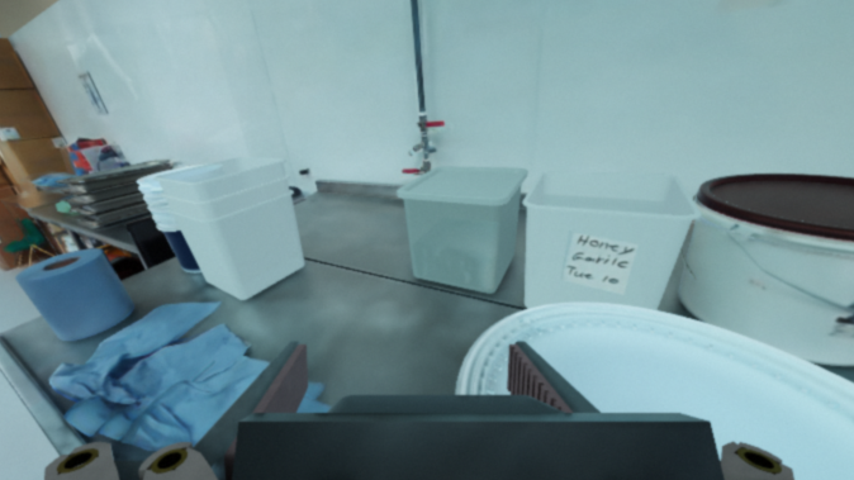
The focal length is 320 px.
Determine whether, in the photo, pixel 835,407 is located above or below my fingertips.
Below

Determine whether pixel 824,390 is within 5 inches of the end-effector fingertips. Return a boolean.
False

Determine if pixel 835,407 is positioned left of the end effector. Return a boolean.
False

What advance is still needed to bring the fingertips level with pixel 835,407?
5.9 centimetres

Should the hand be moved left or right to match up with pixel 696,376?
Right

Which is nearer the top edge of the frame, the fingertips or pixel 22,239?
Pixel 22,239

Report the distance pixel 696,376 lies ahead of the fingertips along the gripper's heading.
8.9 centimetres

